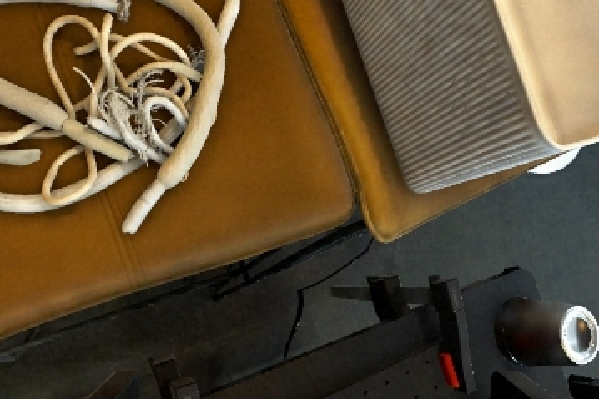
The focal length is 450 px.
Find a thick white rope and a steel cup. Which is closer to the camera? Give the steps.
Thick white rope: at (57, 119), depth ≈ 36.7 cm
Steel cup: at (538, 321), depth ≈ 45.3 cm
Compare the depths: 36.7 < 45.3
Closer to the camera: thick white rope
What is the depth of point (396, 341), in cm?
45.0
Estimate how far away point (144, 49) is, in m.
0.419
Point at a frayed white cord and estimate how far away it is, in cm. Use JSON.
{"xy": [120, 127], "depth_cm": 36.6}
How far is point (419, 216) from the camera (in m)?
0.494
